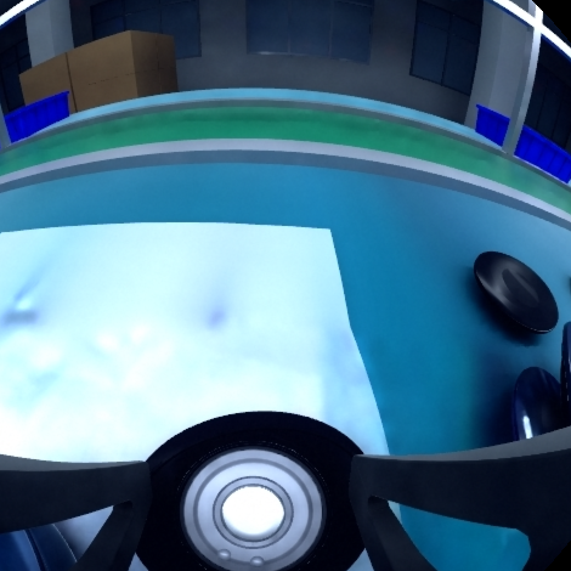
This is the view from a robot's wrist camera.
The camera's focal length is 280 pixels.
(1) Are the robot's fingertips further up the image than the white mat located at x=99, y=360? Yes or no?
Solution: No.
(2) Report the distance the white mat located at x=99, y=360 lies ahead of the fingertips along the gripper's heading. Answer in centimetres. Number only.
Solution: 3.5
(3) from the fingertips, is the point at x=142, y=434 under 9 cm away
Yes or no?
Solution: Yes.
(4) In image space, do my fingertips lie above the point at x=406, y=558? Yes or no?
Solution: Yes.
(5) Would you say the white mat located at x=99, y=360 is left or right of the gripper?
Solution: left
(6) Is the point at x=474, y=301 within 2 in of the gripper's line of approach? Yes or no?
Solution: No.
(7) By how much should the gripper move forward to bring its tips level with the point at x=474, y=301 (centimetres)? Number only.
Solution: 5.5
